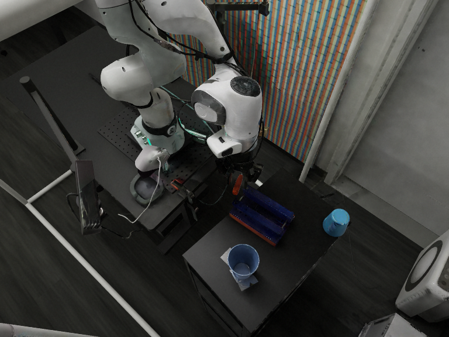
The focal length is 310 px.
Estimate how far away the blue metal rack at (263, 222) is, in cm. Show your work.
Real size ≈ 12.9 cm
Opposite edges: (250, 230), (271, 198)
Apparent size = √((271 − 250)² + (230 − 198)²) = 38 px
Distance from the camera = focal length × real size ÷ apparent size = 310 × 12.9 ÷ 38 = 105.2 cm
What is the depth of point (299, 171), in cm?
233.7
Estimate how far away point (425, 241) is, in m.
2.02
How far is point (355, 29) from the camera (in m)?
1.34
